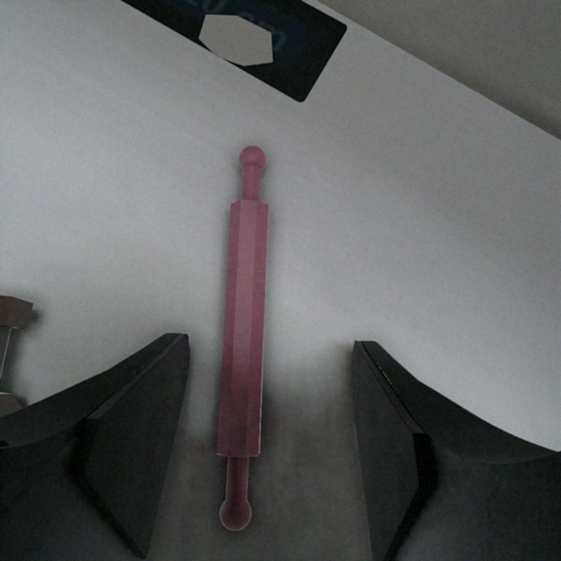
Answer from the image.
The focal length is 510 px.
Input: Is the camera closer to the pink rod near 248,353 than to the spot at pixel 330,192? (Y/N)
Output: Y
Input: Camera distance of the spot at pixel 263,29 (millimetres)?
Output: 184
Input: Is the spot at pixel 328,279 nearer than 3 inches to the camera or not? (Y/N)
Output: N
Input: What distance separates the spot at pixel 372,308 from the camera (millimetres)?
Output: 163
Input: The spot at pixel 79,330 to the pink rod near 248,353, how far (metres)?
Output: 0.057
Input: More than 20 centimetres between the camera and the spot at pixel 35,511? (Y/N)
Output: N
